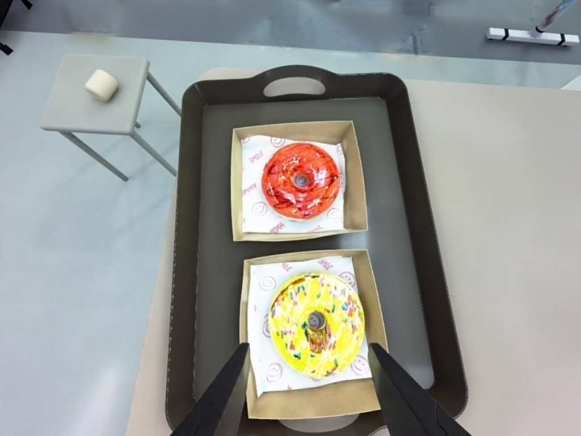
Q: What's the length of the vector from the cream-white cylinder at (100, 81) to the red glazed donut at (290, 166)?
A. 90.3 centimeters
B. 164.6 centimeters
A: A
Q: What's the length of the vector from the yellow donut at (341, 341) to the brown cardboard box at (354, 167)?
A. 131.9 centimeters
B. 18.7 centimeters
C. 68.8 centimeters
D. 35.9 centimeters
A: B
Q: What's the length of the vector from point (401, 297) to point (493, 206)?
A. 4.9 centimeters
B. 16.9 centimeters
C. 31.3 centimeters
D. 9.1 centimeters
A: B
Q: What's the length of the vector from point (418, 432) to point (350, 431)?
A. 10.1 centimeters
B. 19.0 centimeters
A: B
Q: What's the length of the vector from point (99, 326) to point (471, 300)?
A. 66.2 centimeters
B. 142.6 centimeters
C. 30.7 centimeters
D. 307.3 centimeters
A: B
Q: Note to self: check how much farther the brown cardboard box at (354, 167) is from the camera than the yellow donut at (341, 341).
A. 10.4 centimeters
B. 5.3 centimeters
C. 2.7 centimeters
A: B
